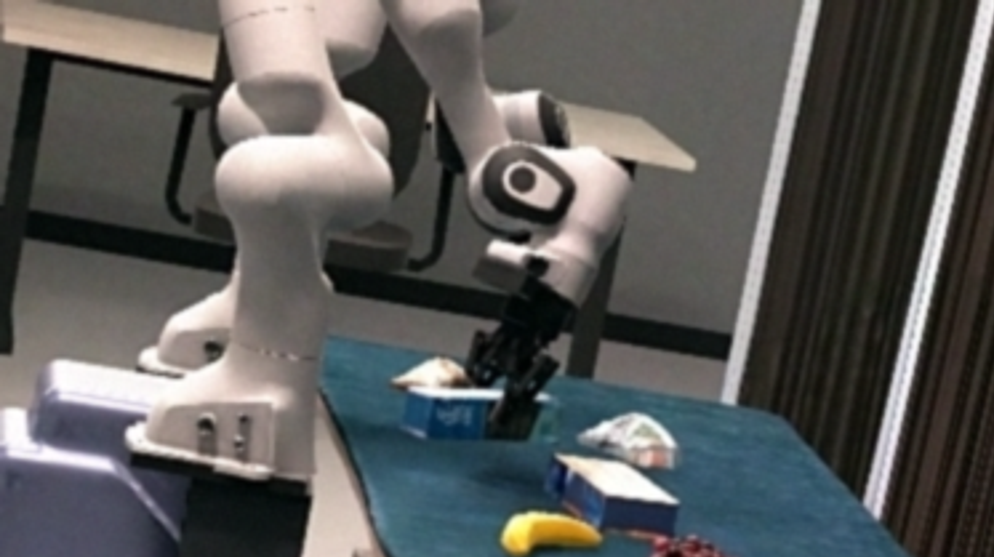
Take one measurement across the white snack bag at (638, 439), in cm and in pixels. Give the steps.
True size ≈ 11.9 cm
Endpoints: (599, 424), (679, 455)
Size in the image = √((679 - 599)² + (455 - 424)²) = 86 px
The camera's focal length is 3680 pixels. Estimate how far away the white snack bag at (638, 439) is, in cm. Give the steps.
Distance from the camera = focal length × true size / size in the image = 3680 × 11.9 / 86 = 509.2 cm
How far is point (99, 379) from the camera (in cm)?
451.3
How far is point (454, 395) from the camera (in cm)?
430.7
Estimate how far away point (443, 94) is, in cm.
441.8
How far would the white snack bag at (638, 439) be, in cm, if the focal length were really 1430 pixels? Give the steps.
Distance from the camera = focal length × true size / size in the image = 1430 × 11.9 / 86 = 197.9 cm
